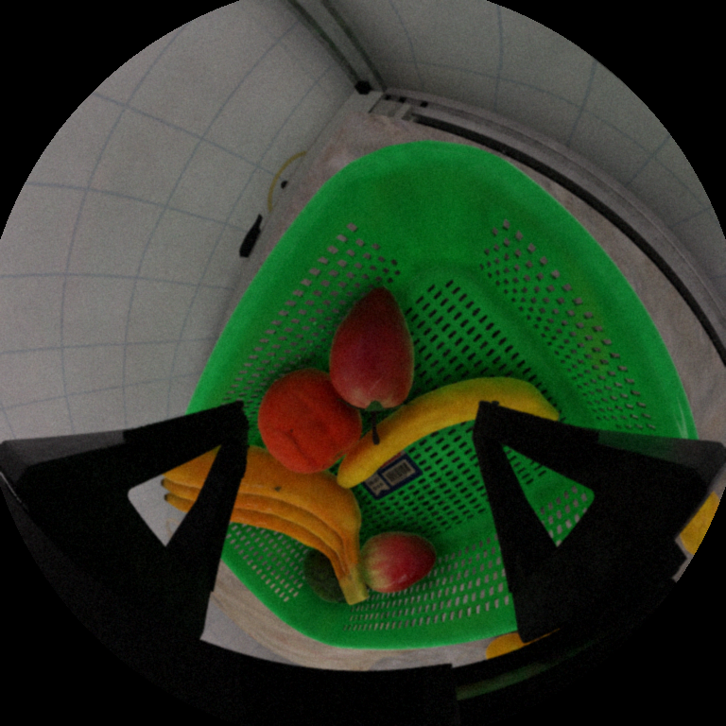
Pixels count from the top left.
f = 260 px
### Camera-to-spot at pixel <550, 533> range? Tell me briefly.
Somewhere near 0.160 metres.

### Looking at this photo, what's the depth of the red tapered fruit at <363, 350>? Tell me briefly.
Roughly 0.145 metres.

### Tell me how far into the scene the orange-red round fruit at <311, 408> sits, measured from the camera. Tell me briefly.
Maybe 0.158 metres.

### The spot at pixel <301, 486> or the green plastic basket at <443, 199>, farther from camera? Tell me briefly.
The farther one is the spot at pixel <301, 486>.

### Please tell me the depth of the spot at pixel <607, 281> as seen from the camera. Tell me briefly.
It's roughly 0.059 metres from the lens.

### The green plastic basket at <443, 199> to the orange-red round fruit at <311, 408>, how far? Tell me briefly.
Around 0.136 metres.

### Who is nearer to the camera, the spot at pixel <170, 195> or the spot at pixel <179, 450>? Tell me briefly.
It looks like the spot at pixel <179, 450> is nearer.

